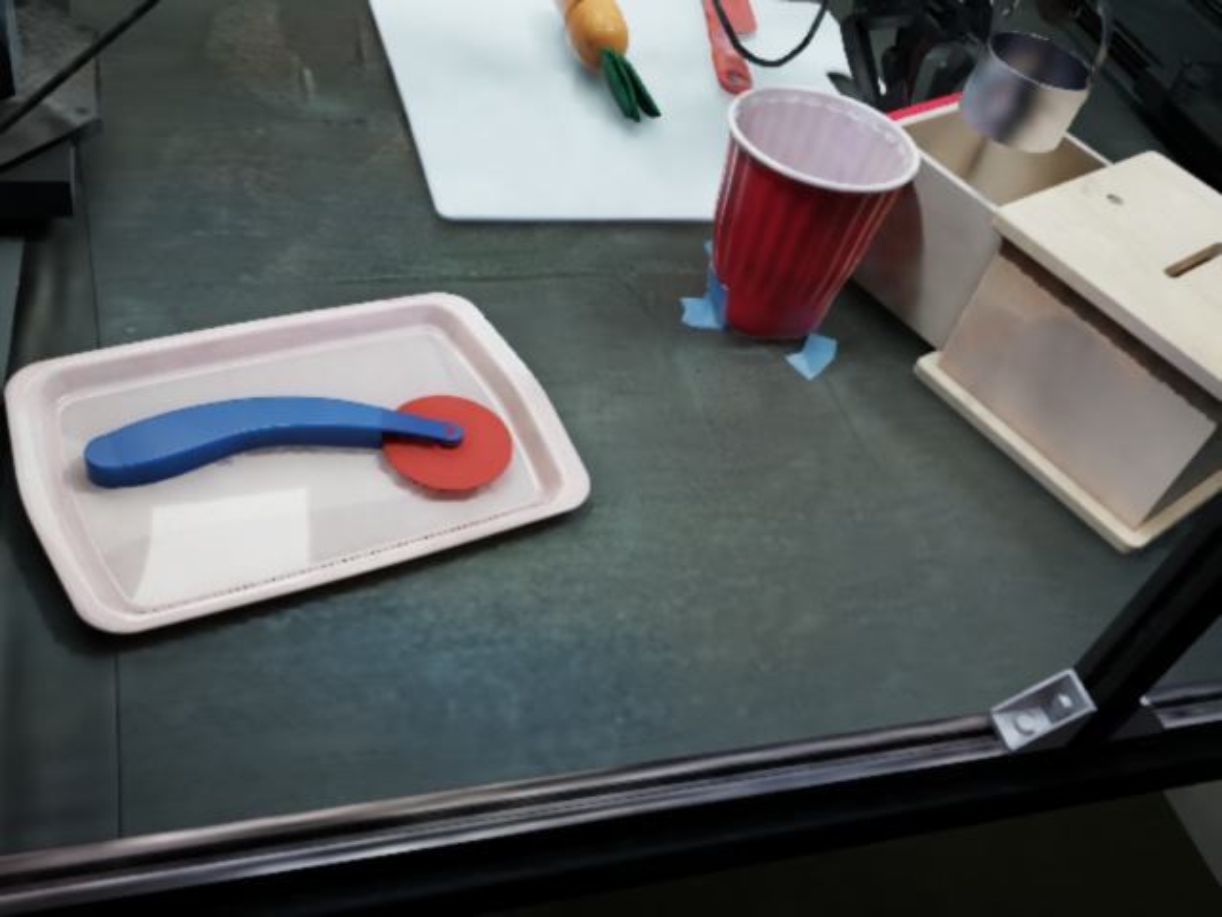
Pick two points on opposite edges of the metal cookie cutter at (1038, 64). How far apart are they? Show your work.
Physical span ≈ 5.5 cm
Endpoints: (989, 40), (1089, 90)
Apparent span = √((1089 − 989)² + (90 − 40)²) = 112 px
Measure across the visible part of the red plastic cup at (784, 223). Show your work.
Physical span ≈ 13.5 cm
Endpoints: (736, 332), (842, 95)
Apparent span = √((842 − 736)² + (332 − 95)²) = 260 px
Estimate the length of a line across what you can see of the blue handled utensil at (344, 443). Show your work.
Physical span ≈ 17.8 cm
Endpoints: (87, 443), (513, 443)
Apparent span = 513 − 87 = 426 px
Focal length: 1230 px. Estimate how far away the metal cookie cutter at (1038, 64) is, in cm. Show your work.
Depth = focal length × physical span / apparent span = 1230 × 5.5 / 112 = 60.4 cm
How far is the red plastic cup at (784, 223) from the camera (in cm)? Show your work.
Depth = focal length × physical span / apparent span = 1230 × 13.5 / 260 = 63.9 cm
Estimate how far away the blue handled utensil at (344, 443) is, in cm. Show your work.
Depth = focal length × physical span / apparent span = 1230 × 17.8 / 426 = 51.4 cm
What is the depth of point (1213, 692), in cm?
53.5
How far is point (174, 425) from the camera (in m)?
0.514
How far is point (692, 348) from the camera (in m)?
0.649
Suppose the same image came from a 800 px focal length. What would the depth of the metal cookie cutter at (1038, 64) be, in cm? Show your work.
Depth = focal length × physical span / apparent span = 800 × 5.5 / 112 = 39.3 cm
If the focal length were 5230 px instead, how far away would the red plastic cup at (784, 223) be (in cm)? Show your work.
Depth = focal length × physical span / apparent span = 5230 × 13.5 / 260 = 271.6 cm
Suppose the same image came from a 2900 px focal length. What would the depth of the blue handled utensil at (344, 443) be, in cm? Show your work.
Depth = focal length × physical span / apparent span = 2900 × 17.8 / 426 = 121.2 cm
